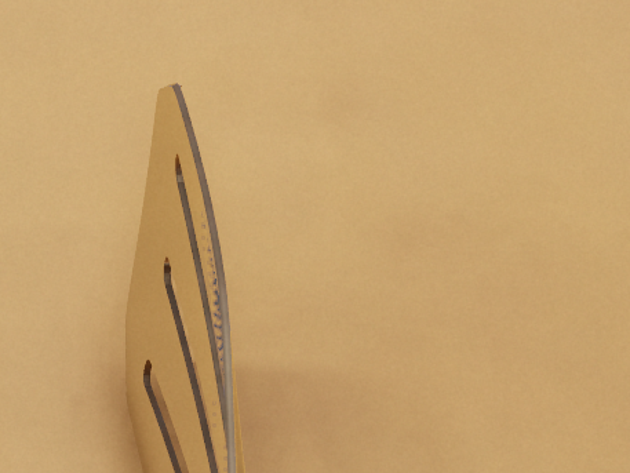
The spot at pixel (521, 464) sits 17.7 inches from the camera.
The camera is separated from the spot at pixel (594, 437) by 18.0 inches.
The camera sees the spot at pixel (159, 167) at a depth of 17.3 inches.
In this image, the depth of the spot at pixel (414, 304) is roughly 18.7 inches.
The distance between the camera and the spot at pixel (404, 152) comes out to 19.9 inches.
